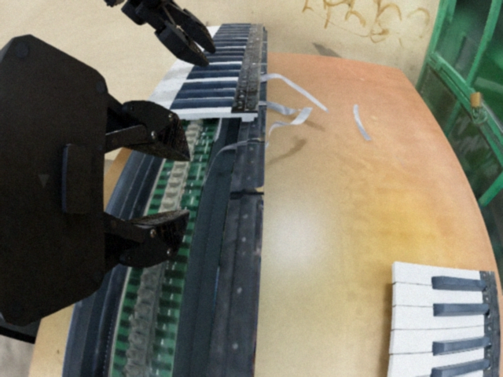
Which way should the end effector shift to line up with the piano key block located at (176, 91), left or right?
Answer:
Confirmed: left.
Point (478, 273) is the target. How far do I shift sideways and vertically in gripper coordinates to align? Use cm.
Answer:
You'd move 33.3 cm to the right and 10.7 cm down.
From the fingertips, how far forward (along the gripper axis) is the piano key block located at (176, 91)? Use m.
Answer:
0.134 m along the approach axis.
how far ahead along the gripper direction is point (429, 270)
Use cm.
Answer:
3.9 cm or so.
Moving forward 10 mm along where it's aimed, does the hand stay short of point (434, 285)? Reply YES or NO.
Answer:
YES
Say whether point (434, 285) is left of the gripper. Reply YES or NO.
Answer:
NO
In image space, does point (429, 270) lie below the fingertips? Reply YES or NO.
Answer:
YES.
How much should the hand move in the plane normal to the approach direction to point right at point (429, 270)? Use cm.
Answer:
To center point (429, 270) on the tool axis, the gripper moves 24.4 cm to the right and 9.0 cm down.
